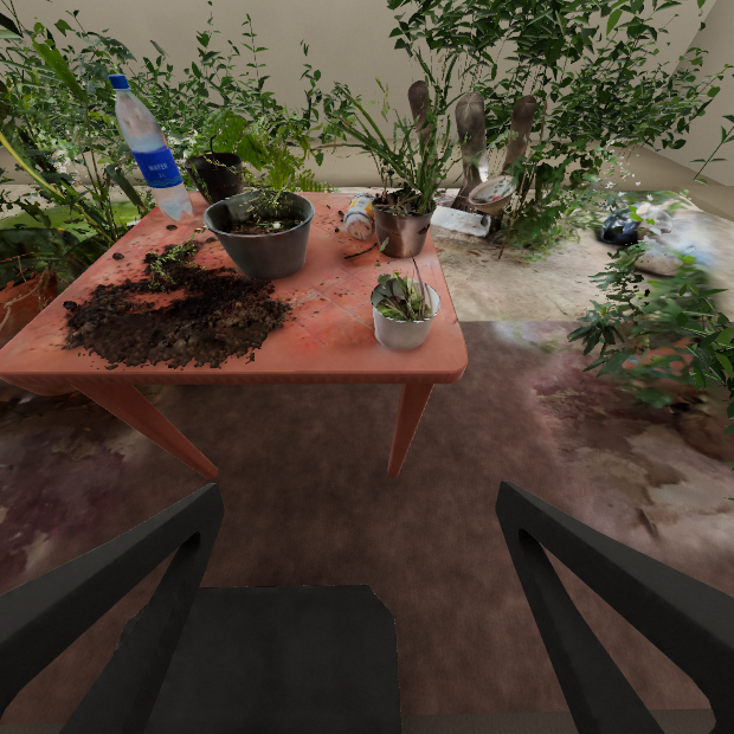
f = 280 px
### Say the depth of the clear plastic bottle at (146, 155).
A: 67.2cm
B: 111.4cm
A

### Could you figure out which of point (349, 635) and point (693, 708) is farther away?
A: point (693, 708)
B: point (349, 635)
A

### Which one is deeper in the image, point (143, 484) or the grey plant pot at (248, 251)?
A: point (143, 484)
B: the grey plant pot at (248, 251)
A

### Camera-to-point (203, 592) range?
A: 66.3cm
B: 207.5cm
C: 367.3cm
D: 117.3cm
A

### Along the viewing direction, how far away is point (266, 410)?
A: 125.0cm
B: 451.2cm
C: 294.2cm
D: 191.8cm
A

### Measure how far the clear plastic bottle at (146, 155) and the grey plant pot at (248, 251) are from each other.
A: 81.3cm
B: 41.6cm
B

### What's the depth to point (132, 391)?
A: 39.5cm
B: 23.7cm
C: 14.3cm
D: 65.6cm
D

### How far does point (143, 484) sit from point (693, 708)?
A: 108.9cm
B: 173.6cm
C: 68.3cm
B

